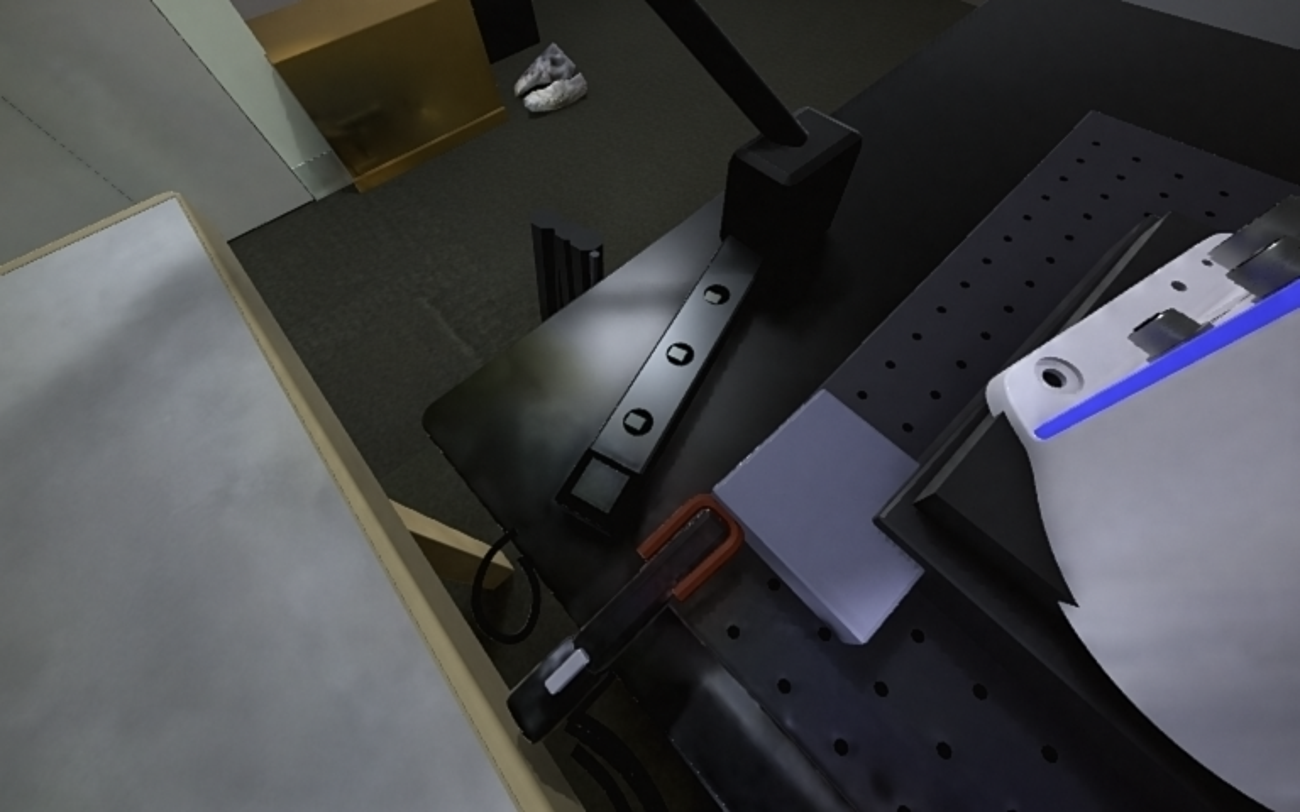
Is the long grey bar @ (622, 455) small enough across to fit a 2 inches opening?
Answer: yes
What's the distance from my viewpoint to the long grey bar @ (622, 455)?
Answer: 8.5 inches
